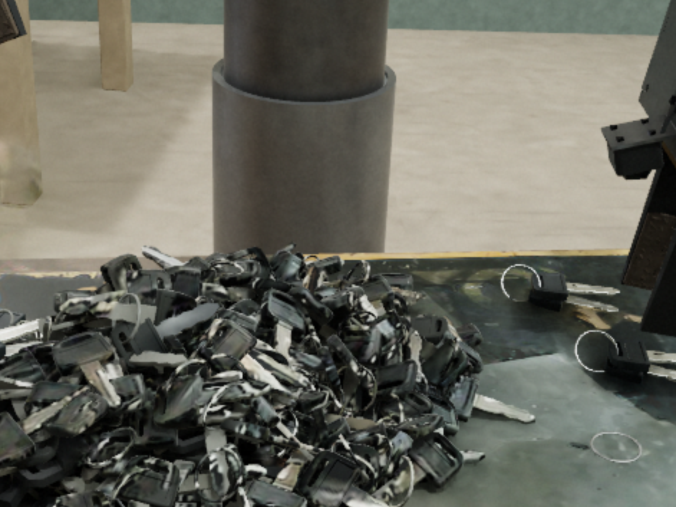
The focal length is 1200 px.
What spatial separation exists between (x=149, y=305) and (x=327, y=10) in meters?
0.424

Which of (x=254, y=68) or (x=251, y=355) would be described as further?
(x=254, y=68)

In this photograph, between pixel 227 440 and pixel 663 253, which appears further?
pixel 663 253

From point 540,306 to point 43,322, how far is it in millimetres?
299

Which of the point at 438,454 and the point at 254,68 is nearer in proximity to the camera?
the point at 438,454

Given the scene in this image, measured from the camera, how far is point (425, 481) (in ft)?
1.856

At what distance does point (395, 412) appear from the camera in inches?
23.27

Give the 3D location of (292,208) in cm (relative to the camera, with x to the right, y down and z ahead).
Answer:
(-3.8, -3.7, 99.4)

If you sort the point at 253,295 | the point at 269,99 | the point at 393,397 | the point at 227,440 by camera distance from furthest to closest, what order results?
1. the point at 269,99
2. the point at 253,295
3. the point at 393,397
4. the point at 227,440

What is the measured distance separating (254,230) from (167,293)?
0.449 m

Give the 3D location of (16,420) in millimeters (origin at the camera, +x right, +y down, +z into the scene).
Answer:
(-145, 75, 541)

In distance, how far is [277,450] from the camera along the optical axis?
1.833ft

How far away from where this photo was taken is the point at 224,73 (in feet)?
3.303

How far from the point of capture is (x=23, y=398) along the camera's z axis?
54.3 cm

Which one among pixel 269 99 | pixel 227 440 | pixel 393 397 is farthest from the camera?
pixel 269 99

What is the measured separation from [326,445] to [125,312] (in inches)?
4.43

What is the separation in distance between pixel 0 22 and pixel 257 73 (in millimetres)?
383

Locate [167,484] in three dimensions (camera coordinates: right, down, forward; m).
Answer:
(-0.073, 0.099, 0.510)

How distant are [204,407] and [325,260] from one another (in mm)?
206

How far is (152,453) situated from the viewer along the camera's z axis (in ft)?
1.742

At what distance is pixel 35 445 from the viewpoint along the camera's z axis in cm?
51.7

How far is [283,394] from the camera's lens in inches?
21.69

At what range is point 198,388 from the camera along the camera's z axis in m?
0.529
